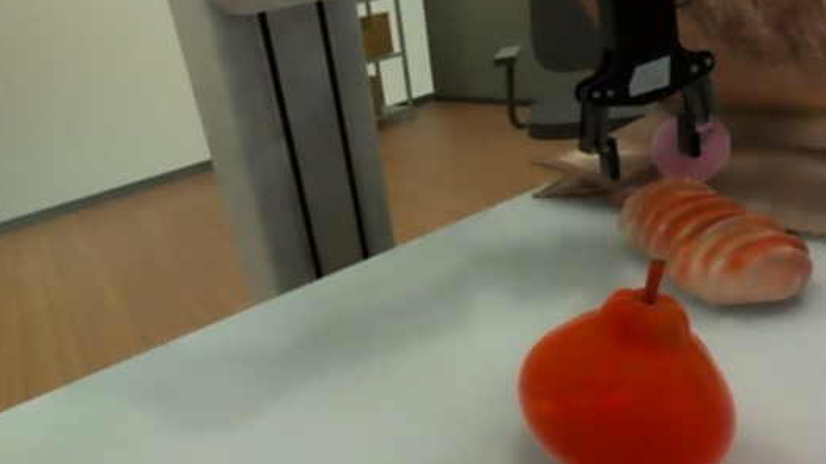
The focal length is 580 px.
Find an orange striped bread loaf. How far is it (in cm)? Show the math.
Position in the image: (683, 219)
Opposite edges: (624, 202), (798, 291)
Size in the image = √((798 − 624)² + (291 − 202)²) = 195 px
Physical size ≈ 13.5 cm
Depth = focal length × physical size ÷ size in the image = 580 × 13.5 ÷ 195 = 40.2 cm
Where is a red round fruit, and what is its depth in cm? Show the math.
Position in the image: (634, 398)
Opposite edges: (536, 441), (710, 353)
Size in the image = √((710 − 536)² + (441 − 353)²) = 195 px
Physical size ≈ 7.9 cm
Depth = focal length × physical size ÷ size in the image = 580 × 7.9 ÷ 195 = 23.5 cm
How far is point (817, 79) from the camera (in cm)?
53.8
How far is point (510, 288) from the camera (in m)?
0.444
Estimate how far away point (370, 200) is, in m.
0.802
